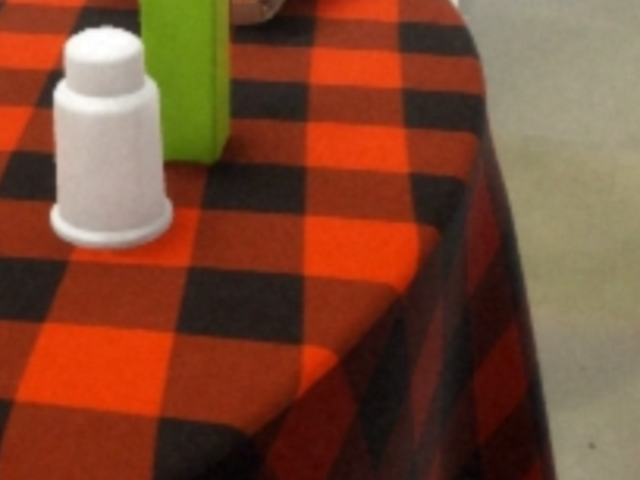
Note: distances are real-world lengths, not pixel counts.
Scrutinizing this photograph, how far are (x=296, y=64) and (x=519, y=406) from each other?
191 mm

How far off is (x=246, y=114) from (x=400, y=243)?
0.122 metres

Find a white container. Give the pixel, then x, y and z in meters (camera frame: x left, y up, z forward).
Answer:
(120,108), at (0.068, 0.045, 0.472)

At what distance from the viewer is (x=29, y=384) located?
1.396ft

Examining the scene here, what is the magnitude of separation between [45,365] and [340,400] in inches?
3.76

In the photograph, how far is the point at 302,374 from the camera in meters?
0.434

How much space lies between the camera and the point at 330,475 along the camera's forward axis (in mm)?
463

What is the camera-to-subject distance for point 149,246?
1.629 ft

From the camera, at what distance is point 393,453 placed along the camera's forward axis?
0.514 m

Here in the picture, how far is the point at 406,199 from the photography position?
531 millimetres

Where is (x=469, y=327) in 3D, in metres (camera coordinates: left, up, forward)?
(-0.064, -0.037, 0.593)

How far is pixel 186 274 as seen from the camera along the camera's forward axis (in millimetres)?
481

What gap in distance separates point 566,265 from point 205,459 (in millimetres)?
1580

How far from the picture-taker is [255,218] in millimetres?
516

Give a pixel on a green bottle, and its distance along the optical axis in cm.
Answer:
[202,67], 52.8 cm

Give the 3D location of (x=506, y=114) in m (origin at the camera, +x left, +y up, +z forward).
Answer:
(-0.323, 0.217, 2.365)
